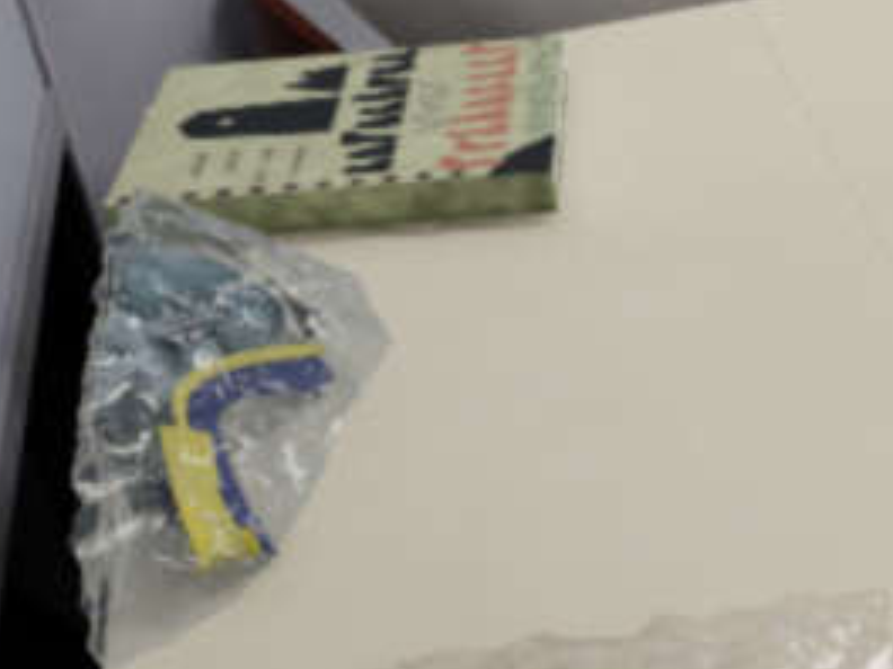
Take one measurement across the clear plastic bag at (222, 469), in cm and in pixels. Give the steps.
True span ≈ 11.0 cm
Edges: (82, 395), (300, 511)
Span in the image = sqrt((300 - 82)^2 + (511 - 395)^2) = 247 px
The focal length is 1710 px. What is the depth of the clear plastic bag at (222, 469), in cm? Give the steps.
Distance from the camera = focal length * true span / span in the image = 1710 * 11.0 / 247 = 76.2 cm
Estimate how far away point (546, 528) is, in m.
0.763
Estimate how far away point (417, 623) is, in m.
0.721
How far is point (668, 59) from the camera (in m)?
1.126
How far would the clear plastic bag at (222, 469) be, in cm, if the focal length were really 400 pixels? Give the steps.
Distance from the camera = focal length * true span / span in the image = 400 * 11.0 / 247 = 17.8 cm
